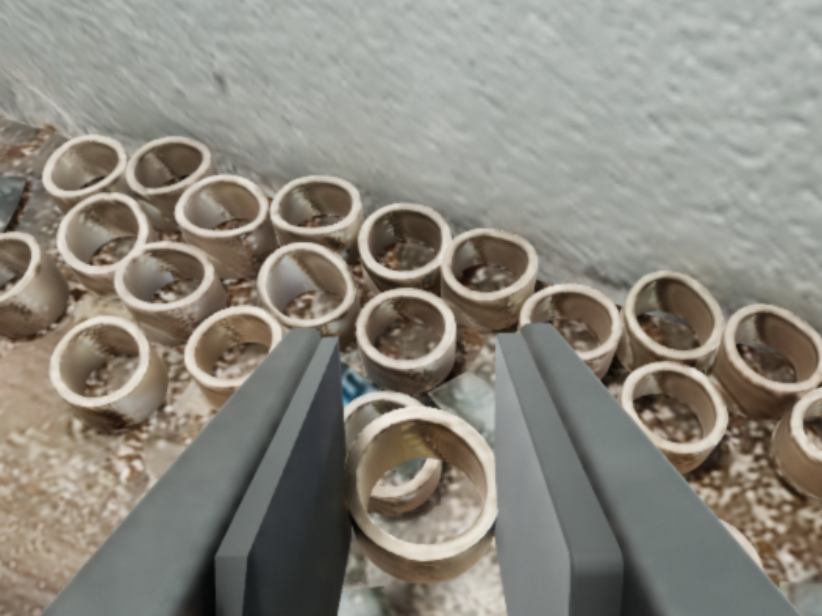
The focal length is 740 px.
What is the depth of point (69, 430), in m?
0.157
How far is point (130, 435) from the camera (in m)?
0.156
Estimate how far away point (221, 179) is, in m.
0.169
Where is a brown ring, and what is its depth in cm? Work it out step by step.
Pixel: (383, 435)
Edge pixels: (420, 406), (420, 583)
Apparent size = 583 - 406 = 177 px
True size: about 2.3 cm
Depth = focal length * true size / apparent size = 740 * 2.3 / 177 = 9.6 cm
